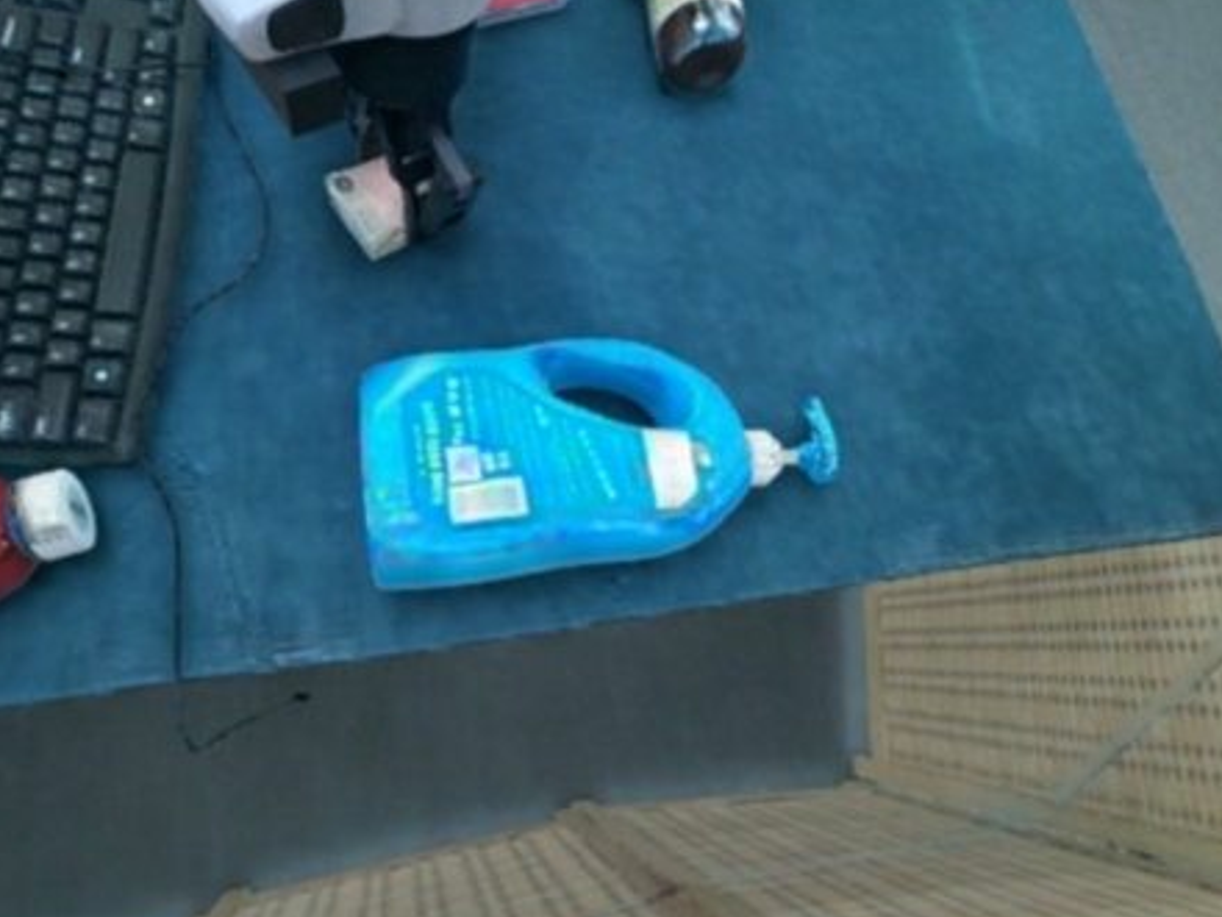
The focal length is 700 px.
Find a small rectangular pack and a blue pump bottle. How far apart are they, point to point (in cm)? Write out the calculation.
Small rectangular pack: at (367, 193), depth ≈ 44.2 cm
Blue pump bottle: at (467, 498), depth ≈ 35.9 cm
Difference across the image ≈ 20.1 cm
Depth difference = 44.2 - 35.9 = 8.3 cm
Straight-line distance = √(difference across the image² + depth difference²) = √(20.1² + 8.3²) = 21.7 cm
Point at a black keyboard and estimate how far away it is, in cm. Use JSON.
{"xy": [20, 329], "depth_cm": 37.7}
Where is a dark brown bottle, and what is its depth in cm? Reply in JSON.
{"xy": [706, 4], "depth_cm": 50.6}
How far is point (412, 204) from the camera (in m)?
0.411
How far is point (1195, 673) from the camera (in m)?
0.717
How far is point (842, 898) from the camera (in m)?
0.648
